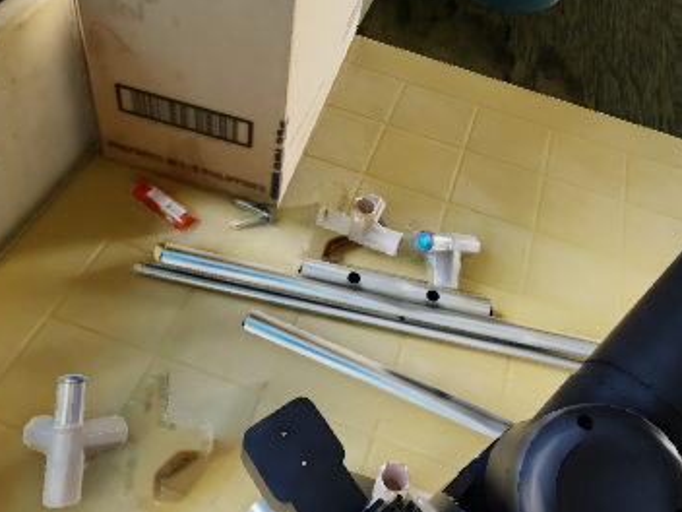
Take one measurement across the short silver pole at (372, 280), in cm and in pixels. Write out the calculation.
Actual size ≈ 20.2 cm
Edges: (302, 265), (492, 307)
Size in the image = √((492 − 302)² + (307 − 265)²) = 195 px
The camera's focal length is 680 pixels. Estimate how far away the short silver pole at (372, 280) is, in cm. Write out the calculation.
Distance from the camera = focal length × actual size / size in the image = 680 × 20.2 / 195 = 70.4 cm
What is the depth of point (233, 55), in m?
0.630
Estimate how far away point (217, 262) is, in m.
0.692
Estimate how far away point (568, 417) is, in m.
0.306
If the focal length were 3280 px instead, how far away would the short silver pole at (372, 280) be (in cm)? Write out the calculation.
Distance from the camera = focal length × actual size / size in the image = 3280 × 20.2 / 195 = 339.8 cm
